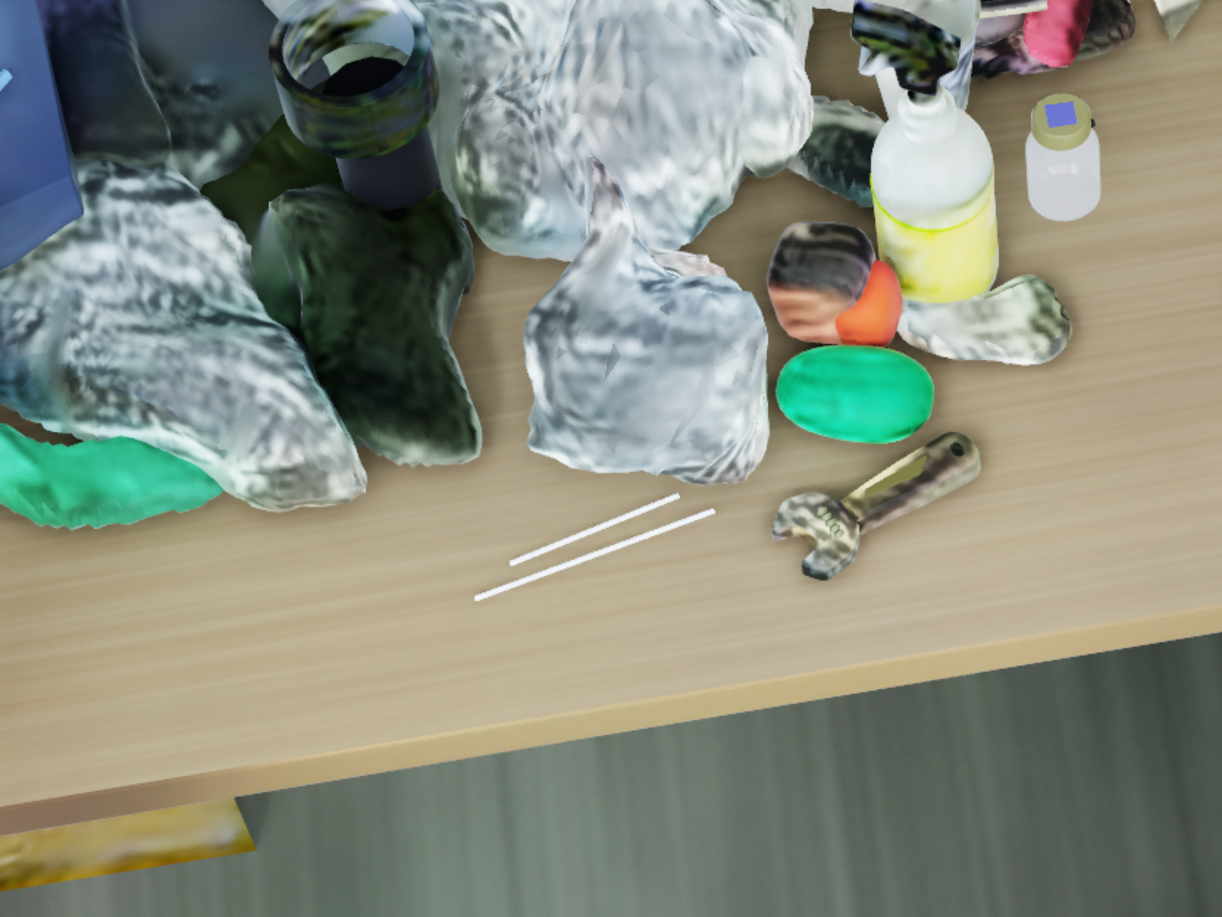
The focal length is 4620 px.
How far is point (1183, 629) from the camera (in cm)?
253.0
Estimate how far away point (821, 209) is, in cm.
268.0
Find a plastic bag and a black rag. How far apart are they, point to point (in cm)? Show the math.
Plastic bag: pixel (243, 393), depth ~ 254.9 cm
Black rag: pixel (342, 268), depth ~ 258.2 cm
Offset in the image plane ~ 8.5 cm
Depth offset = 258.2 - 254.9 = 3.3 cm
Distance = sqrt(offset in the image plane**2 + depth offset**2) = sqrt(8.5**2 + 3.3**2) = 9.1 cm
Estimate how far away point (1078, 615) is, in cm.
251.7
